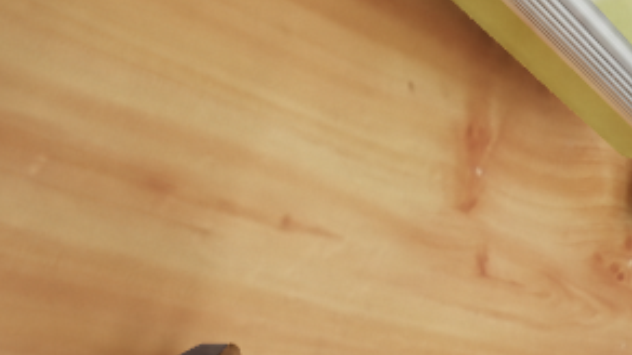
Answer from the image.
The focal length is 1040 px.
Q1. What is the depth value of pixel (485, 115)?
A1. around 11.3 inches

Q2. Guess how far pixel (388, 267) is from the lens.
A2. around 10.5 inches

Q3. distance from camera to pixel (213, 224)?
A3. around 8.9 inches

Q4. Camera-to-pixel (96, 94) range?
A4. around 8.0 inches

